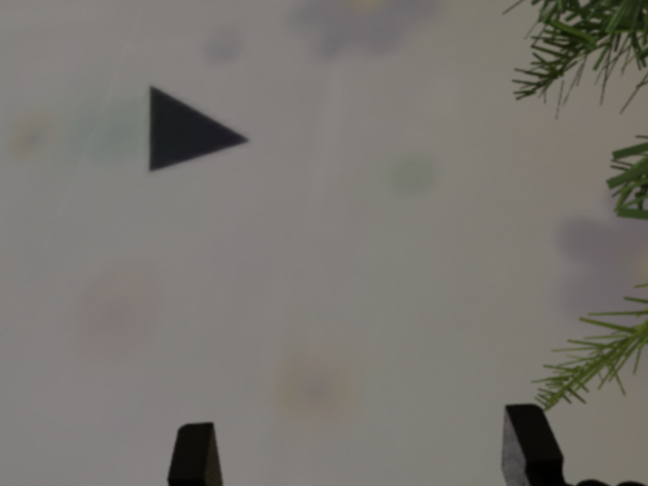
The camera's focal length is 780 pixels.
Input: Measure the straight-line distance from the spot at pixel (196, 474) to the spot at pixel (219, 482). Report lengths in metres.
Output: 0.019 metres
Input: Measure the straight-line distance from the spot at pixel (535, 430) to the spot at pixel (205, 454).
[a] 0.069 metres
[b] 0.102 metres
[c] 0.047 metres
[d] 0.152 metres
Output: a
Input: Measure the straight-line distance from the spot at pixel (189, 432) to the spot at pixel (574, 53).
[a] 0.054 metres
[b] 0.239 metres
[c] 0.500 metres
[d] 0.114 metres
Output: d
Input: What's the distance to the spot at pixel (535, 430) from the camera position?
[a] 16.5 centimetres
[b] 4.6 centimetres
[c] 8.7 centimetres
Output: a
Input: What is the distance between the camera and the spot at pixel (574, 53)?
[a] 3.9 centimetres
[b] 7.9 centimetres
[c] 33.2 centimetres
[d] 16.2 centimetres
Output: d
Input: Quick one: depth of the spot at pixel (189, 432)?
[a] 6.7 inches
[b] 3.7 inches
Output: a
